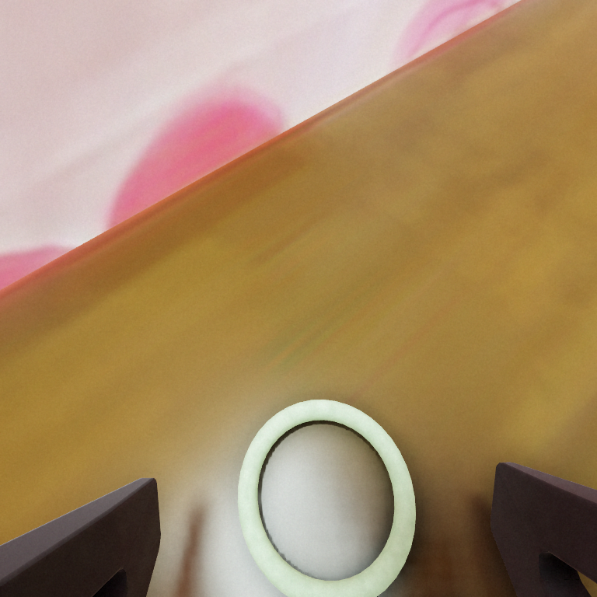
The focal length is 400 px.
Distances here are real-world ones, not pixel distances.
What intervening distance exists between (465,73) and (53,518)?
0.23m

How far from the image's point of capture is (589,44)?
201mm

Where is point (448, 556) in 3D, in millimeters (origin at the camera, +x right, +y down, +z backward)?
(33, 57, -89)

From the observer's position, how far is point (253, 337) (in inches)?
4.78

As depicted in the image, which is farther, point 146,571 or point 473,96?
point 473,96

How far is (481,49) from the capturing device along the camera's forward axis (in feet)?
0.67

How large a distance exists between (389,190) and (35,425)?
13.7 cm

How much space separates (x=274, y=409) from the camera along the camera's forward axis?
0.11 meters

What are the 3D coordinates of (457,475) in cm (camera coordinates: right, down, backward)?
(3.9, 4.3, -9.8)

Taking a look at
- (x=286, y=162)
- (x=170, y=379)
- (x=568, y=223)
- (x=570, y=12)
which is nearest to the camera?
(x=170, y=379)

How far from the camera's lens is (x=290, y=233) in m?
0.14

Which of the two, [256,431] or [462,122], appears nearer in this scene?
[256,431]

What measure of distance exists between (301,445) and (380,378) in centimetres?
2.8

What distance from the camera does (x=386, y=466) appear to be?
9.6 cm

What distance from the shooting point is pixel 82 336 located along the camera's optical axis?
125 millimetres

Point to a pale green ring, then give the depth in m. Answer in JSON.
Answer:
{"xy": [247, 490], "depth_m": 0.092}

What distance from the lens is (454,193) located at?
150 millimetres

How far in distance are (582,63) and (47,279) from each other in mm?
252
